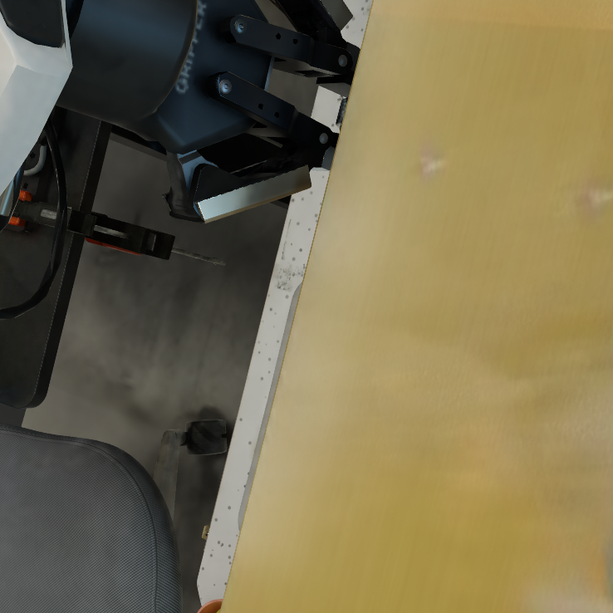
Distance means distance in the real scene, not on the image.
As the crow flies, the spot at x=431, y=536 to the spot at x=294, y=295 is 507 millimetres.
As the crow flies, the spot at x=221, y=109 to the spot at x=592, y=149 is 151 millimetres.
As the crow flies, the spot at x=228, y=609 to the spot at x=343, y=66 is 236 millimetres.
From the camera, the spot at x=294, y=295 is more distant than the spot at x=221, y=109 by 452 millimetres.
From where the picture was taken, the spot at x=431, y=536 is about 354 millimetres away.
